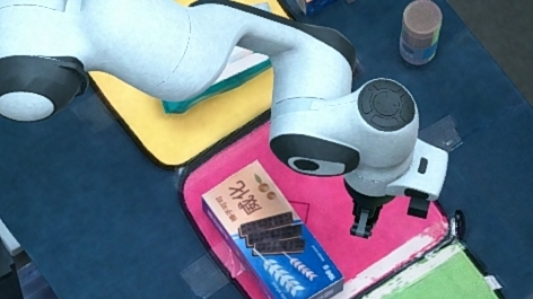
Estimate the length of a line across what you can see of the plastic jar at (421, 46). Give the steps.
Physical span ≈ 5.0 cm
Edge pixels: (399, 42), (435, 49)
Span in pixels = √((435 - 399)² + (49 - 42)²) = 37 px
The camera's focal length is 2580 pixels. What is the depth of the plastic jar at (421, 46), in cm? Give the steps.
Depth = focal length · physical span / span in pixels = 2580 · 5.0 / 37 = 348.6 cm
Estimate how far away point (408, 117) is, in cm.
308.0
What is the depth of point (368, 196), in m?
3.242
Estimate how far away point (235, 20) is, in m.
3.040
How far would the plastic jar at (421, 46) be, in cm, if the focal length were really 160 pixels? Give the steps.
Depth = focal length · physical span / span in pixels = 160 · 5.0 / 37 = 21.6 cm
